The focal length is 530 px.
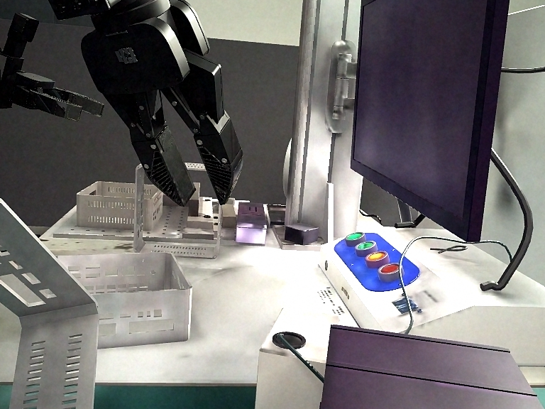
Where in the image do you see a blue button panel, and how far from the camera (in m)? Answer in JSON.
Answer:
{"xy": [371, 268], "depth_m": 0.686}

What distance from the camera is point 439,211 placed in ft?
1.753

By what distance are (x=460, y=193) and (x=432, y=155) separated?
0.252 ft

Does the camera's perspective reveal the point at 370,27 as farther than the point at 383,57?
Yes

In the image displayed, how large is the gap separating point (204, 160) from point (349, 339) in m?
0.182

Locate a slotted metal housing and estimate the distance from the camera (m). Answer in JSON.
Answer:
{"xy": [163, 286], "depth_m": 0.659}

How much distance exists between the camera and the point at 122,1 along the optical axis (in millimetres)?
355

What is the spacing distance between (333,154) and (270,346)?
603 mm

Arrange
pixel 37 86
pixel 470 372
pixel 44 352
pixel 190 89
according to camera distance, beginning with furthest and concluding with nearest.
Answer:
pixel 37 86, pixel 190 89, pixel 44 352, pixel 470 372

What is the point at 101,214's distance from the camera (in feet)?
2.986

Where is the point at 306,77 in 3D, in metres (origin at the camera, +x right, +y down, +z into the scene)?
(0.057, -0.215, 0.907)

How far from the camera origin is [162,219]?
101.1cm

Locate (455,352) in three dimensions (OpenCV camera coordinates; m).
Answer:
(0.125, 0.101, 0.364)

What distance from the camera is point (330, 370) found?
12.85 inches

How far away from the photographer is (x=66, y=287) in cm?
35.7

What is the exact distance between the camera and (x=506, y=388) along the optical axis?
1.046ft

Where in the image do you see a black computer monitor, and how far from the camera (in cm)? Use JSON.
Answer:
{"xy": [408, 118], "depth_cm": 63.1}

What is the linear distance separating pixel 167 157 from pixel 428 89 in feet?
0.966

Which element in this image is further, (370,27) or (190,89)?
(370,27)

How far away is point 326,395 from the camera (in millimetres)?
299
